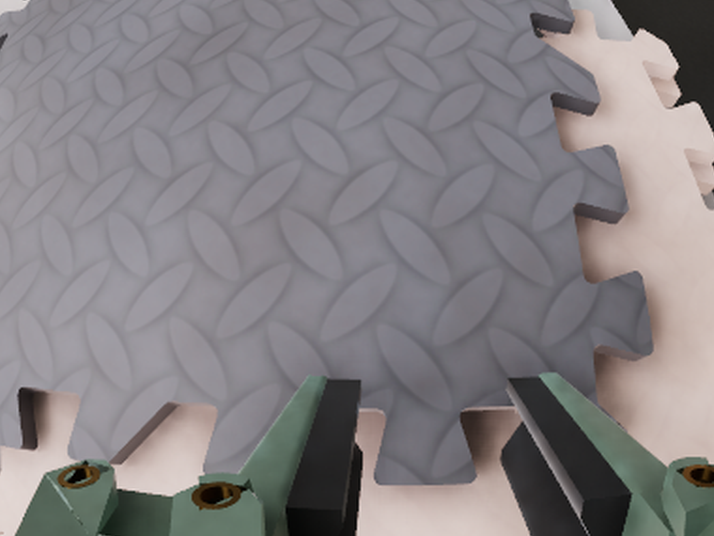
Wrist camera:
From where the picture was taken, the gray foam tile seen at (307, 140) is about 16 cm away.
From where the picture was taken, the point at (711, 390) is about 13 cm away.
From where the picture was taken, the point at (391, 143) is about 16 cm away.
